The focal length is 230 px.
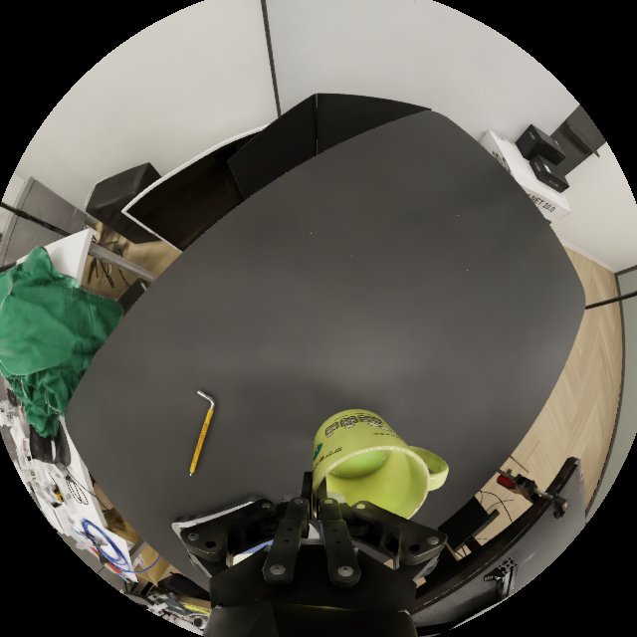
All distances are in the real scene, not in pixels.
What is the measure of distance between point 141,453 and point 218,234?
42.4 cm

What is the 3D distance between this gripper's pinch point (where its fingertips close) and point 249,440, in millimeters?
191

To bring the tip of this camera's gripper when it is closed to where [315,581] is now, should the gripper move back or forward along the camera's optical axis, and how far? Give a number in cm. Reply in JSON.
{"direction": "back", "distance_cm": 10.1}

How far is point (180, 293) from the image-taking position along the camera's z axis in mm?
329

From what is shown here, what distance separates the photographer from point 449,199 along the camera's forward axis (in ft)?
1.17

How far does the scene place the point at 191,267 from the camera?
33.4 cm

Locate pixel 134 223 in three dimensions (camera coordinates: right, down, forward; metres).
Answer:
(-0.971, -0.503, 0.891)

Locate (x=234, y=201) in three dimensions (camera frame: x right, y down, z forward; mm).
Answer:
(-378, -526, 911)

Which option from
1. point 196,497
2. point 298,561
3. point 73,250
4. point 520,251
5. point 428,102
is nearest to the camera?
point 298,561

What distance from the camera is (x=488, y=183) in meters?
0.37

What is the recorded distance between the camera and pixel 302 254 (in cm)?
33.7

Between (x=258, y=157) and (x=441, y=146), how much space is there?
0.54 metres

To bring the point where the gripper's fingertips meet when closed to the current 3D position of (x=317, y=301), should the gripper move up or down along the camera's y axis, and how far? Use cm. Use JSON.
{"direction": "up", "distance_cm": 15.0}

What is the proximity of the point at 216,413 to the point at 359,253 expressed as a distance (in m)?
0.33

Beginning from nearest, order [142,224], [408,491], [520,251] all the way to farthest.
1. [408,491]
2. [520,251]
3. [142,224]

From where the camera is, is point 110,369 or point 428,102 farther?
point 428,102

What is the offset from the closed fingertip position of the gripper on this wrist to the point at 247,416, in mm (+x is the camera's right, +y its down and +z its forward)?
(-100, 17, 158)

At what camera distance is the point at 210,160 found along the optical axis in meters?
0.63

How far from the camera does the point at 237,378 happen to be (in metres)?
0.31

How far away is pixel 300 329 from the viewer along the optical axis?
32.4 cm

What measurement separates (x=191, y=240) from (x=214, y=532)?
1.22m

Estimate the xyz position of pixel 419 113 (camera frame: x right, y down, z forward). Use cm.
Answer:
(25.7, -52.1, 39.1)

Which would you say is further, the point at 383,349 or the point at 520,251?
the point at 520,251

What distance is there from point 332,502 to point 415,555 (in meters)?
0.06

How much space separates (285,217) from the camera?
0.34m

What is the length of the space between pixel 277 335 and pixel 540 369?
523 mm

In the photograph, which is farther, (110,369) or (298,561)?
(110,369)
